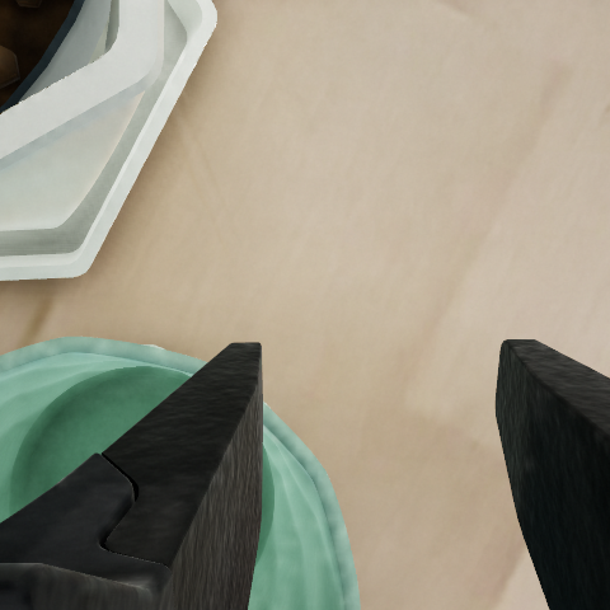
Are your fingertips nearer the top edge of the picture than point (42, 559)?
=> yes
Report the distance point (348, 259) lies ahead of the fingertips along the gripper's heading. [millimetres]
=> ~135 millimetres
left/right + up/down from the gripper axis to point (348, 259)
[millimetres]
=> right by 7 millimetres / down by 39 millimetres
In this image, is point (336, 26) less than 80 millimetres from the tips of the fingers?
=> no
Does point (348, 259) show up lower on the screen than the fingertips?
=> no
